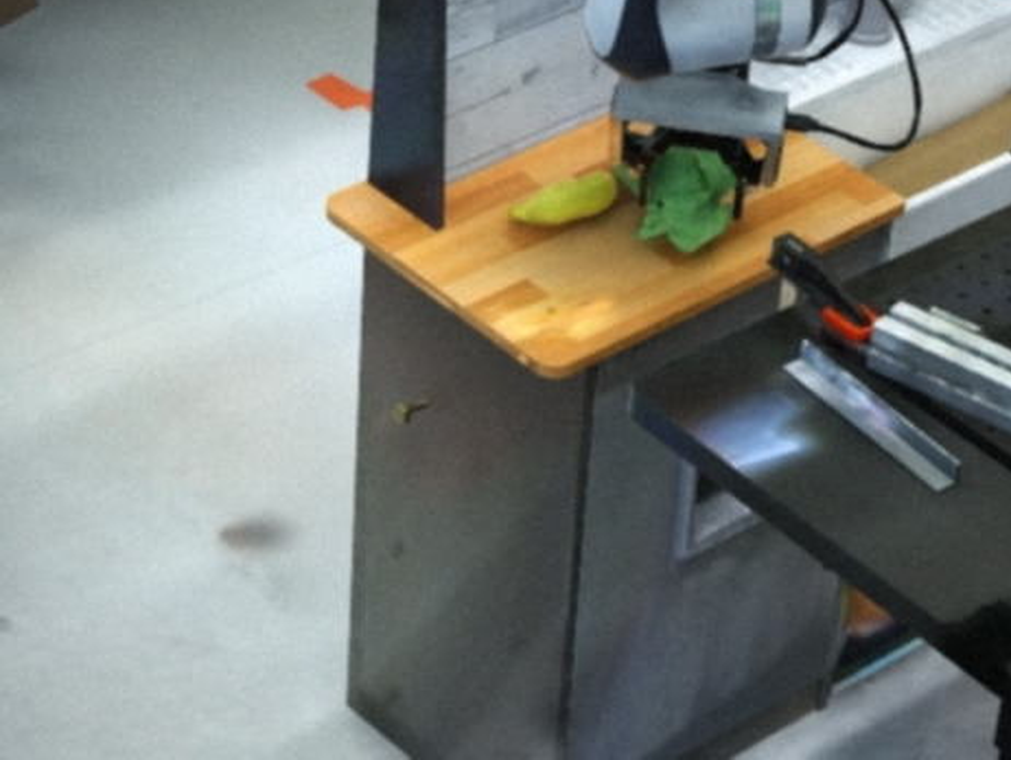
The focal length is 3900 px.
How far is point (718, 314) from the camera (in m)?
3.160
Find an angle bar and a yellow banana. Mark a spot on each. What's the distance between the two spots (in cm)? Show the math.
Angle bar: at (924, 456), depth ≈ 273.6 cm
Yellow banana: at (567, 209), depth ≈ 316.4 cm
Offset across the image ≈ 32.6 cm
Depth offset = 316.4 - 273.6 = 42.8 cm
Distance = √(offset across the image² + depth offset²) = √(32.6² + 42.8²) = 53.8 cm
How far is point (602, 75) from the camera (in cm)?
329.5
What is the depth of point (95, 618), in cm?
361.6
